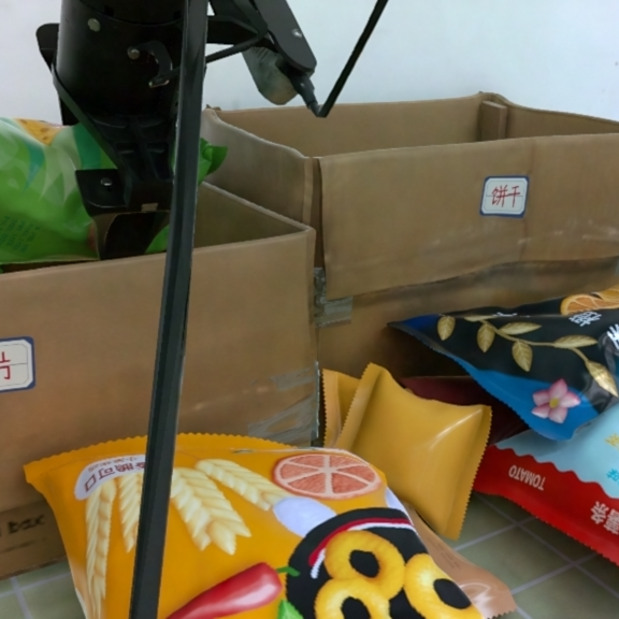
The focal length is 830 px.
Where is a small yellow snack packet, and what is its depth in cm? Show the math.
Position in the image: (440, 469)
Opposite edges: (344, 426), (475, 474)
Size in the image = √((475 − 344)² + (474 − 426)²) = 140 px
Actual size ≈ 7.8 cm
Depth = focal length × actual size / size in the image = 830 × 7.8 / 140 = 46.2 cm
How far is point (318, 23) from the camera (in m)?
0.619
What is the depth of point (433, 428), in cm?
42.9
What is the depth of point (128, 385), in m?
0.384
